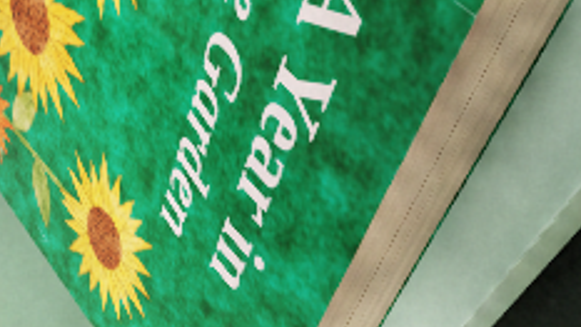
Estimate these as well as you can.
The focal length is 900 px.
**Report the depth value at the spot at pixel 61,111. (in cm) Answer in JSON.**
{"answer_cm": 20.4}

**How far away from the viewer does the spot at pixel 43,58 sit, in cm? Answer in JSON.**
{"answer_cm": 20.4}

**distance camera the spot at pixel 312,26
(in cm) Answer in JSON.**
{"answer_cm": 13.6}

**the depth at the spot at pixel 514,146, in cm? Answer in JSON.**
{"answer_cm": 14.1}

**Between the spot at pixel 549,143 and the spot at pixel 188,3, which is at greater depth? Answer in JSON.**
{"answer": "spot at pixel 188,3"}

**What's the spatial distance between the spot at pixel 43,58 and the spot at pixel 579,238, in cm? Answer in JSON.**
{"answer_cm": 12.0}

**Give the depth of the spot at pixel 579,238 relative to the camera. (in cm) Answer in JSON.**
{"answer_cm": 15.6}

